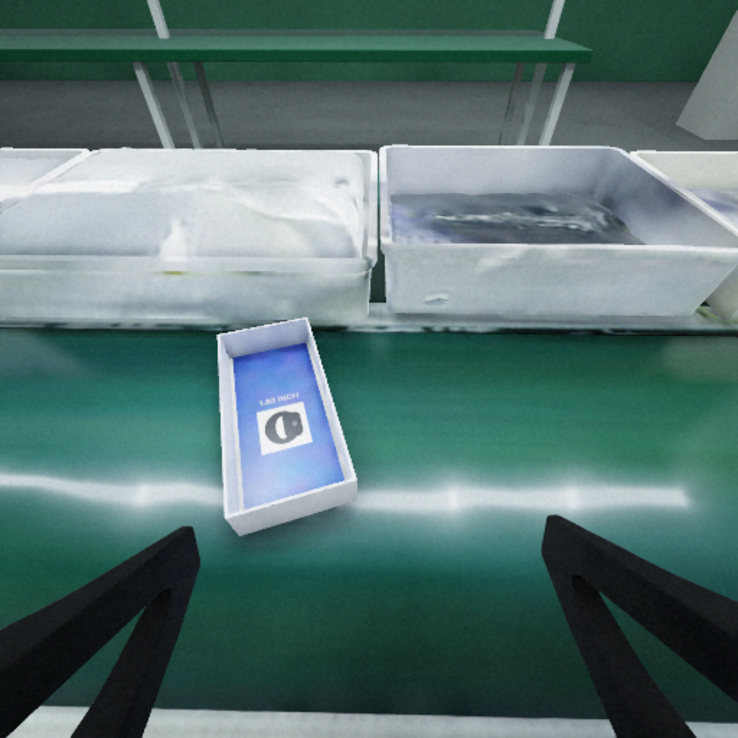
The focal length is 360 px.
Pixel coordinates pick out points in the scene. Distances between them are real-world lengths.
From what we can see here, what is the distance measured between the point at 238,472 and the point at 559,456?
20.6 centimetres

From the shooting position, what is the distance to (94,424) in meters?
0.250

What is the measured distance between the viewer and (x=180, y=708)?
0.153 metres

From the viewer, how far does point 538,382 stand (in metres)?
0.275

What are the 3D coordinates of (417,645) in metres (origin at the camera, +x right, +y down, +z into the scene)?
(0.023, 0.129, 0.168)

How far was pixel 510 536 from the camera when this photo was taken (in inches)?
7.87

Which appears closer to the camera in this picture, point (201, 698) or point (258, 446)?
point (201, 698)

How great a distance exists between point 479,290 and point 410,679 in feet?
0.870

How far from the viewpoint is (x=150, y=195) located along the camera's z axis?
0.333 m

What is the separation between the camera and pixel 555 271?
292mm

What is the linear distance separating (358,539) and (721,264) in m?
0.346

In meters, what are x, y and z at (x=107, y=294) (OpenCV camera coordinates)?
(-0.221, -0.063, 0.303)

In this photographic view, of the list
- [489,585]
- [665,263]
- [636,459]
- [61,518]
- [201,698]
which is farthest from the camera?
[665,263]

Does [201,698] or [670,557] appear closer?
[201,698]

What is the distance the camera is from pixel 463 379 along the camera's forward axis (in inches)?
10.92

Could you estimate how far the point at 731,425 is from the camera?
0.249m

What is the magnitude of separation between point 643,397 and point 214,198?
391 millimetres
